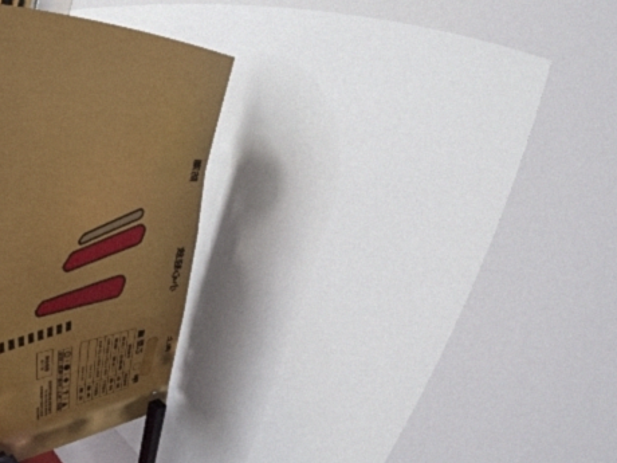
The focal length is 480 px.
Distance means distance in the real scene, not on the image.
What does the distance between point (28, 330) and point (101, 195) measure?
24.1 centimetres

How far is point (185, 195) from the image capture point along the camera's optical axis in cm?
82.9

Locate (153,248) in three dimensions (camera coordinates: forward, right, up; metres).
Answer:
(0.808, -0.269, -0.026)

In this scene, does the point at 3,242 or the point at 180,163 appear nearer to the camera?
the point at 3,242

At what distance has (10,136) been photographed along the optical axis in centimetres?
53.2

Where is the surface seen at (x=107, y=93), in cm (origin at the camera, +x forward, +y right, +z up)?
(63.4, -27.8, 20.9)

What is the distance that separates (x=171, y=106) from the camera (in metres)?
0.736

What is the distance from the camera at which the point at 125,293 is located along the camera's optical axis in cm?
78.6

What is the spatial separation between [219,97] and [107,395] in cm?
59.4

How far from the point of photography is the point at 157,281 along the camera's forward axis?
2.759 ft

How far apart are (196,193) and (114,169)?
0.614 feet

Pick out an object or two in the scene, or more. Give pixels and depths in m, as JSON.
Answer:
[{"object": "tan cardboard", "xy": [74, 367], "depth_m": 0.736}]

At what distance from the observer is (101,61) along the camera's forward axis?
1.990 ft

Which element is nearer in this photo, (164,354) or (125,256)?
(125,256)

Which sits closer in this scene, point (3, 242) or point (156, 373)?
point (3, 242)

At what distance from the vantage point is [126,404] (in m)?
0.875

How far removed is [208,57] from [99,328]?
500mm

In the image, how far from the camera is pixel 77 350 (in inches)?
28.80
